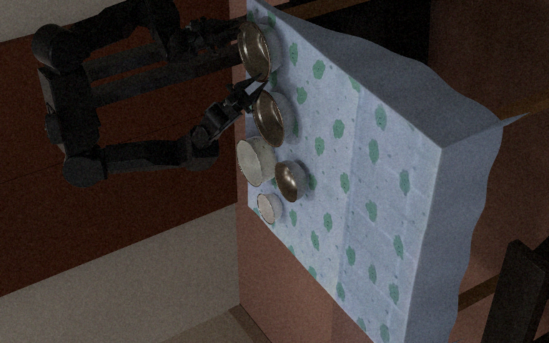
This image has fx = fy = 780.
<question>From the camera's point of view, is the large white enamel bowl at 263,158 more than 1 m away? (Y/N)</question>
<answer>Y</answer>
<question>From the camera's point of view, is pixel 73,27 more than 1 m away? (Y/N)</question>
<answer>Y</answer>
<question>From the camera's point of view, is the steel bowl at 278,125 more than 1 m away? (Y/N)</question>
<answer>Y</answer>
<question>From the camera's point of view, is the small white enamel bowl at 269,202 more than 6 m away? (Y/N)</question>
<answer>N</answer>
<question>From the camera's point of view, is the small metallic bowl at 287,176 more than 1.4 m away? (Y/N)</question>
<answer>Y</answer>
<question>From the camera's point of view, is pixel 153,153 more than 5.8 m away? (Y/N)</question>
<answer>N</answer>
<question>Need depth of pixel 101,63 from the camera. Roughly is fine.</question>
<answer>2.5 m</answer>
